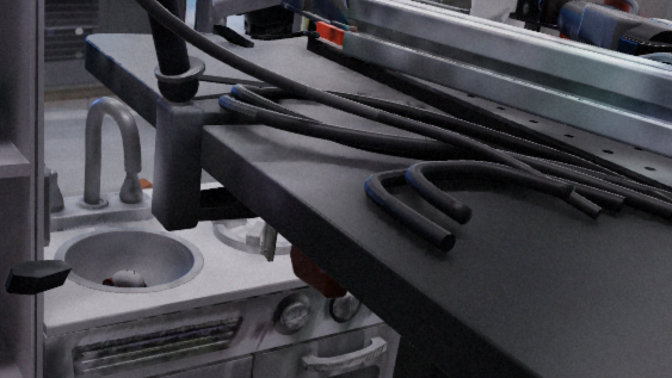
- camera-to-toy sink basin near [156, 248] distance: 98 centimeters
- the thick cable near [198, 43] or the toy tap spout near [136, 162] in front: the thick cable
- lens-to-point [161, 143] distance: 39 centimeters
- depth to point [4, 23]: 72 centimeters
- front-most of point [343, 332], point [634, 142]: point [634, 142]
